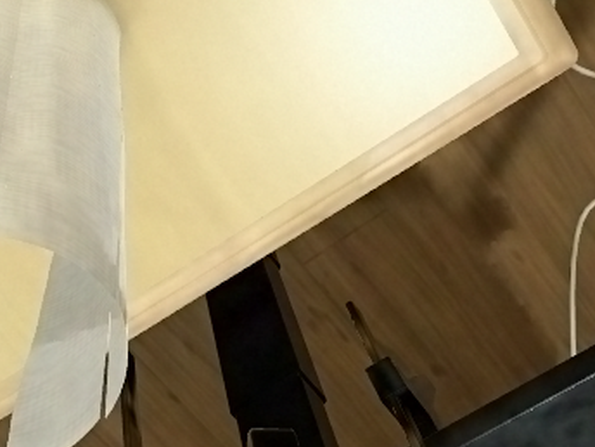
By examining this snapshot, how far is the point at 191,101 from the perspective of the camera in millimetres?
446

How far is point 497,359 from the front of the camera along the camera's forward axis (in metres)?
1.58

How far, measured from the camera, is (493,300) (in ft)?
4.99

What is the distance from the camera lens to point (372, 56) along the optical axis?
0.46 meters

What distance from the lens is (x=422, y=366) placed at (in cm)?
155.8

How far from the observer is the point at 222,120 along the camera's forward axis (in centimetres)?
45.4
